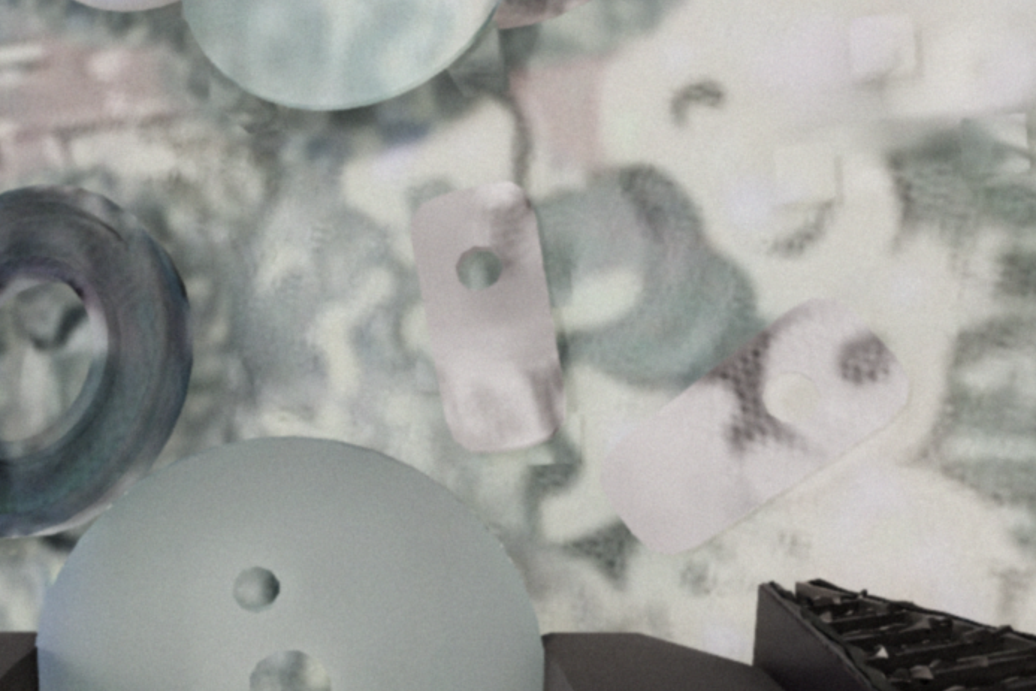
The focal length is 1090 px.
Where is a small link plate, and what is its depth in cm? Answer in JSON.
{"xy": [518, 362], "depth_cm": 13.0}
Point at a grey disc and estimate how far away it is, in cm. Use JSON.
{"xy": [364, 542], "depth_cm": 9.2}
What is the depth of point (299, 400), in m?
0.141
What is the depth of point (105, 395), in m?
0.140
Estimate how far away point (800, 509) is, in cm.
12.0
